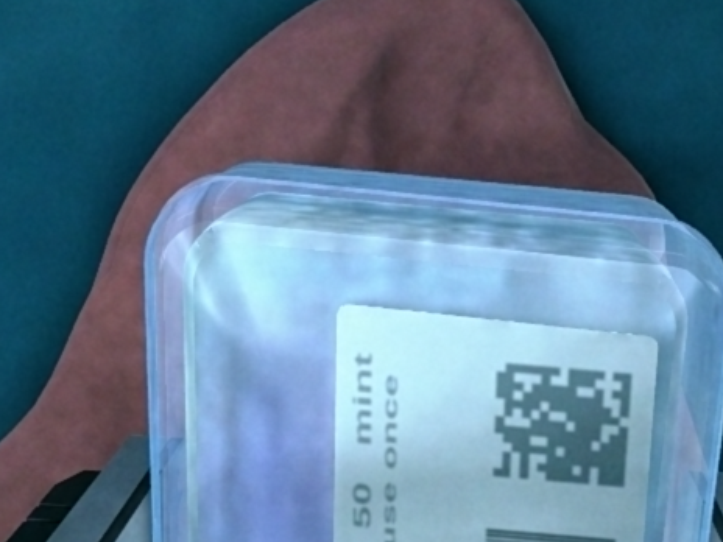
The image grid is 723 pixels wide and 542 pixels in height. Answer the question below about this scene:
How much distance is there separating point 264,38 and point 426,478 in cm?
7.4

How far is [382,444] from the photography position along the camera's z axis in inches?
5.01

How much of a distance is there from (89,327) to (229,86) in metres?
0.040

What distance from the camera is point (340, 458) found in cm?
12.8

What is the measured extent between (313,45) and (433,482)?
0.227 feet

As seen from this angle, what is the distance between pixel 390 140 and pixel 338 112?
0.011 m

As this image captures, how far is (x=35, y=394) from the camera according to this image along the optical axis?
19.2 centimetres

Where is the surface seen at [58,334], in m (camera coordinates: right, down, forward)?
(-0.047, 0.010, 0.190)

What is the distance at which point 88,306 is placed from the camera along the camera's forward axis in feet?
0.583

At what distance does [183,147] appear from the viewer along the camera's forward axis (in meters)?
0.173

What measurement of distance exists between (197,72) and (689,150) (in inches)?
2.96

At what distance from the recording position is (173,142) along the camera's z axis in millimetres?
174

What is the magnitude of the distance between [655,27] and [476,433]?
83mm

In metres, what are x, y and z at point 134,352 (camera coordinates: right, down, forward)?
(-0.033, 0.012, 0.178)

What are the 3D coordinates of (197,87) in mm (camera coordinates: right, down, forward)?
(-24, -27, 182)

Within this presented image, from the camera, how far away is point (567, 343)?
0.123 metres

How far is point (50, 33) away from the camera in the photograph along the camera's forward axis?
18.0cm

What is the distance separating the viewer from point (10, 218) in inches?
7.32
